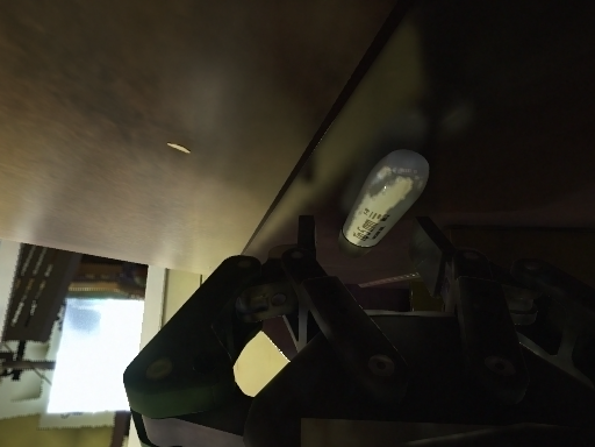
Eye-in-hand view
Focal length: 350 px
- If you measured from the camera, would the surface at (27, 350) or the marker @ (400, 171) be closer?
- The marker @ (400, 171)
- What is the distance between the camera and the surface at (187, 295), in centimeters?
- ~93.7 centimeters
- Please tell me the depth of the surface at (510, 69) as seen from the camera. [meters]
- ~0.080 meters
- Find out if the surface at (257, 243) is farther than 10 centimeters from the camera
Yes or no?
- Yes
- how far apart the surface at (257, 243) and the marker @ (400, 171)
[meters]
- ~0.181 meters
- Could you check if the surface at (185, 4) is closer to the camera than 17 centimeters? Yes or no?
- Yes
